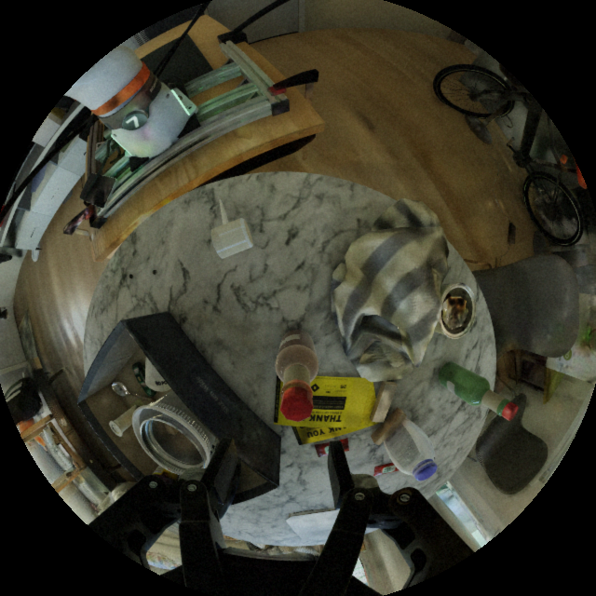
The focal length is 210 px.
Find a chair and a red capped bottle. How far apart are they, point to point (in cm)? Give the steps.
Chair: at (494, 437), depth ≈ 65.8 cm
Red capped bottle: at (294, 348), depth ≈ 22.0 cm
Difference across the image ≈ 135.3 cm
Depth difference = 65.8 - 22.0 = 43.8 cm
Straight-line distance = √(difference across the image² + depth difference²) = √(135.3² + 43.8²) = 142.2 cm
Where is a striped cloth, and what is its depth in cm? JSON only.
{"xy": [379, 275], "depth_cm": 24.8}
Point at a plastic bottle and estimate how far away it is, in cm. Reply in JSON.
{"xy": [406, 440], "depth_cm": 26.3}
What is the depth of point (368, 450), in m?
0.332
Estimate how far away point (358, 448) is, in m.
0.331
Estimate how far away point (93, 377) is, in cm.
22.8
